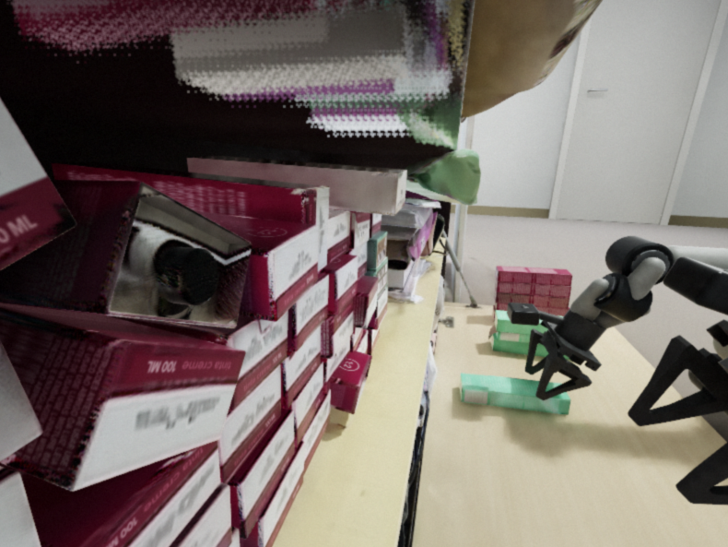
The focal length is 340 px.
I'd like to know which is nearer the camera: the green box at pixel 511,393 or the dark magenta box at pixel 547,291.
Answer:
the green box
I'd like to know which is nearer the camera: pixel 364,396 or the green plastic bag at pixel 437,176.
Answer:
pixel 364,396
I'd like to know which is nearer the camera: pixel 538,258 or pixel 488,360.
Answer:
pixel 488,360
